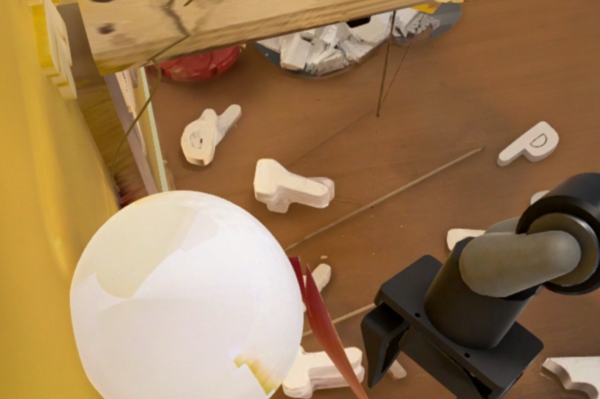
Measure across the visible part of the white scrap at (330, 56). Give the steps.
Actual size ~ 3.4 cm
Opposite edges: (311, 66), (342, 52)
Size in the image = sqrt((342 - 311)**2 + (66 - 52)**2) = 34 px
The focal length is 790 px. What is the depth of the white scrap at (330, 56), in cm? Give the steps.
Distance = focal length * actual size / size in the image = 790 * 3.4 / 34 = 79.0 cm
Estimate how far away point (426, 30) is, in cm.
78.5
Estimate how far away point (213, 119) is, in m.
0.73
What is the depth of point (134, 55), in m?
0.42
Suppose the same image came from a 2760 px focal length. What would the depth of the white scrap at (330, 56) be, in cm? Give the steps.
Distance = focal length * actual size / size in the image = 2760 * 3.4 / 34 = 276.0 cm
